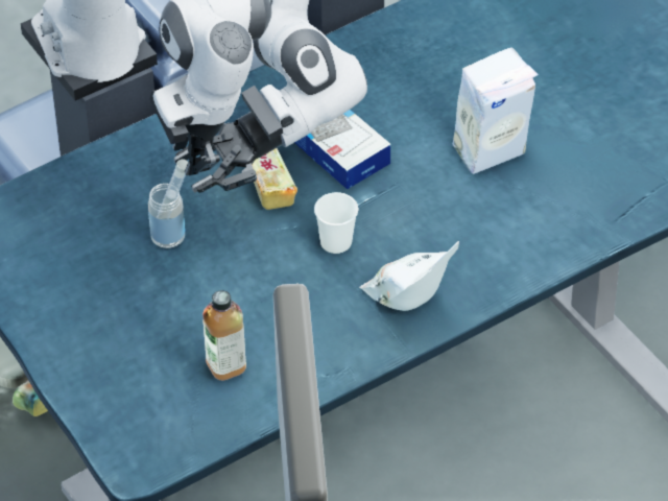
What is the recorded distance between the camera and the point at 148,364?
465.2 cm

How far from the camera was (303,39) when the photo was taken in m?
4.657

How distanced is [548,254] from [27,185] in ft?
3.005

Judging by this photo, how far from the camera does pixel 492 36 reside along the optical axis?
16.888 ft

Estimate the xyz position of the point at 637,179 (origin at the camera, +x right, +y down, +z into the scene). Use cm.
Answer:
(53.0, -12.5, 491.2)

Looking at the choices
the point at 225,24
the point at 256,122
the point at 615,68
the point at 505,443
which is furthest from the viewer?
the point at 505,443

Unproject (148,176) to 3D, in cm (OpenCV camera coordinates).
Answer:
(-32.4, -12.9, 492.7)

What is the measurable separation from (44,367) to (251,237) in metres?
0.439

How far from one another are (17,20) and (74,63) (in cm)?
124.8

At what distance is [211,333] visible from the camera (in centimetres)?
452.9

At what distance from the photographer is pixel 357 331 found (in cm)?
469.4

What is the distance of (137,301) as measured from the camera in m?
4.742

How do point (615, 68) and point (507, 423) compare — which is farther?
point (507, 423)

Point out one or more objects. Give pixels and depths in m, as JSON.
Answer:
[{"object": "amber drink bottle", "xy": [231, 363], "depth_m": 4.594}, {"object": "clear jar", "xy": [170, 231], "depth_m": 4.775}, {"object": "clear tube", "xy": [175, 185], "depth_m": 4.695}, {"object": "white snack bag", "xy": [413, 287], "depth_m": 4.622}, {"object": "white cup", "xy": [328, 209], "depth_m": 4.805}]

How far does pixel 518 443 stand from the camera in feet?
17.941

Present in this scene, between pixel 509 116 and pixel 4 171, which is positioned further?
pixel 4 171

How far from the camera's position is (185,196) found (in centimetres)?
489.6

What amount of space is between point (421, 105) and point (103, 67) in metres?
0.571
